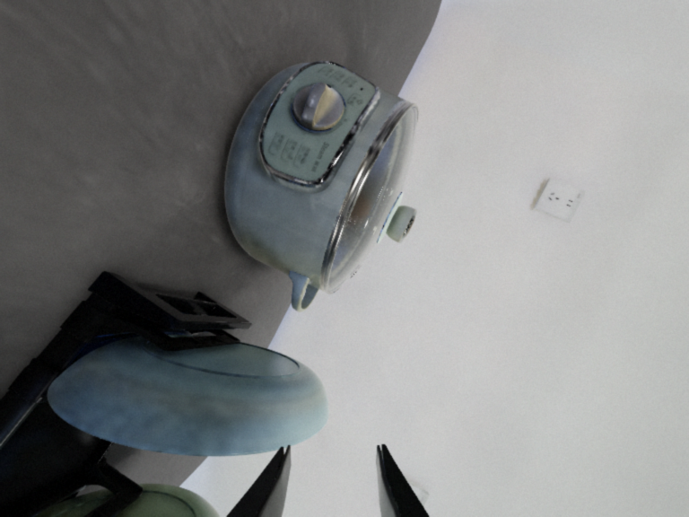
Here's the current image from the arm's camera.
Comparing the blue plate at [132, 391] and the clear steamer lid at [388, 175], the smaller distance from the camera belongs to the blue plate.
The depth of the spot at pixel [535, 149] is 58.4 cm.
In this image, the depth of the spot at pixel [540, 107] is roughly 59.2 cm.
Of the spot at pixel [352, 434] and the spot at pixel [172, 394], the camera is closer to the spot at pixel [172, 394].
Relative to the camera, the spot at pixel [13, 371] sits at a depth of 14.9 cm.
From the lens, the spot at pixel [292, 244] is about 20.9 cm away.
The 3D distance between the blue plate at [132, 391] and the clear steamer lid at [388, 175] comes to 22.2 cm.
